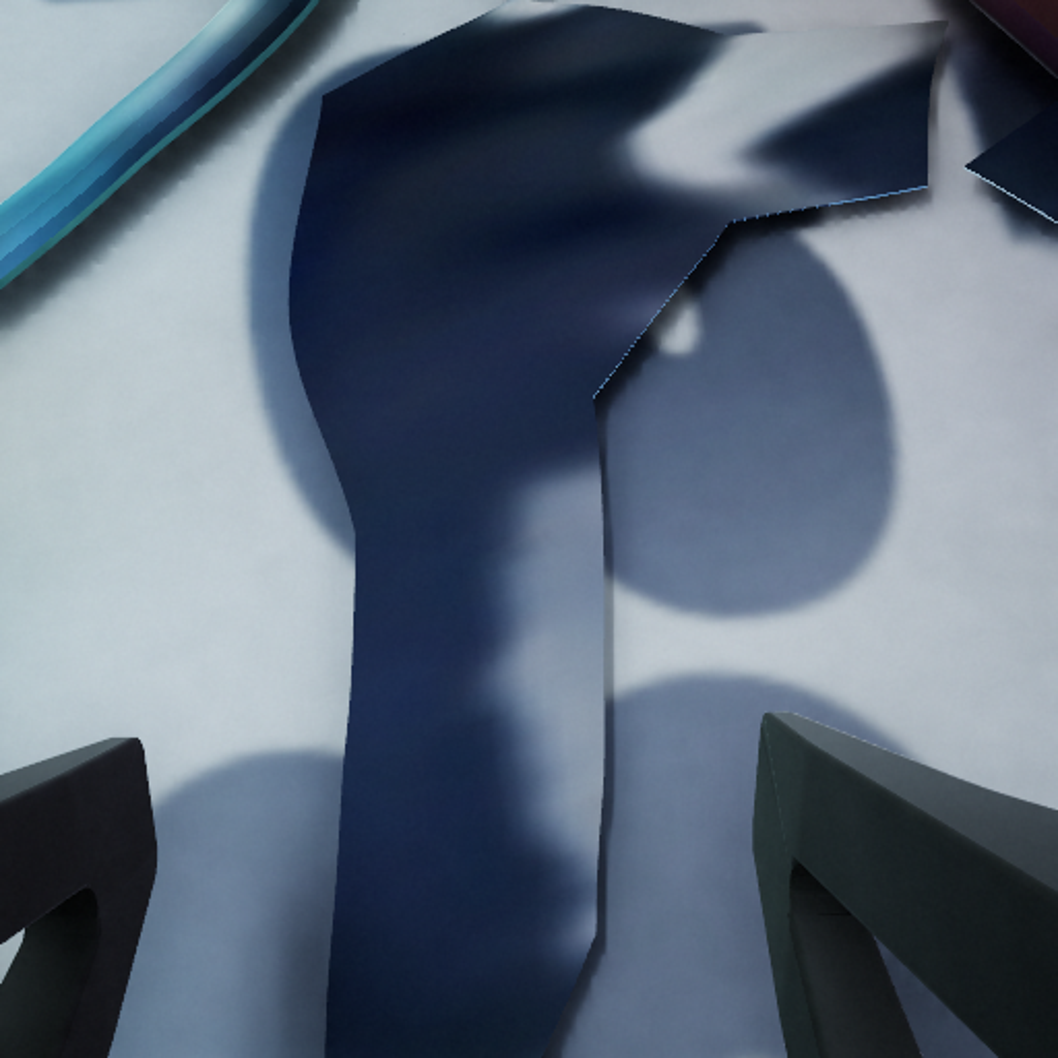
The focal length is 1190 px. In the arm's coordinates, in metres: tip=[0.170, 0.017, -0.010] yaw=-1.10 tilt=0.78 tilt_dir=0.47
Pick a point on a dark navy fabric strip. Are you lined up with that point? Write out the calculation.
Dark navy fabric strip: pixel (503, 236)
Spot straight below the gripper: (463, 830)
Error right in the picture ≈ 0.004 m
Error up in the picture ≈ 0.076 m
Picture right, in the arm's axes = (cos(yaw), sin(yaw)) = (cos(-1.10), sin(-1.10)) = (0.454, -0.891)
Picture up, in the arm's axes = (-sin(yaw), cos(yaw)) = (0.891, 0.454)
Move = error right · picture right + error up · picture up = 0.004 · (0.454, -0.891) + 0.076 · (0.891, 0.454) = (0.070, 0.031) m
Goal = tip + move = (0.170, 0.017) + (0.070, 0.031) = (0.240, 0.048) m
Distance to move = √(0.070² + 0.031²) = 0.077 m
Lined up (within 0.02 m)? 0.077 ≥ 0.02, so no
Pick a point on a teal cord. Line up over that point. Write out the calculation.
Teal cord: pixel (259, 23)
Spot straight below the gripper: (463, 830)
Error right in the picture ≈ -0.031 m
Error up in the picture ≈ 0.112 m
Picture right, in the arm's axes = (cos(yaw), sin(yaw)) = (cos(-1.10), sin(-1.10)) = (0.454, -0.891)
Picture up, in the arm's axes = (-sin(yaw), cos(yaw)) = (0.891, 0.454)
Move = error right · picture right + error up · picture up = -0.031 · (0.454, -0.891) + 0.112 · (0.891, 0.454) = (0.086, 0.078) m
Goal = tip + move = (0.170, 0.017) + (0.086, 0.078) = (0.256, 0.095) m
Distance to move = √(0.086² + 0.078²) = 0.116 m
Lined up before moving (within 0.02 m)? 0.116 ≥ 0.02, so no
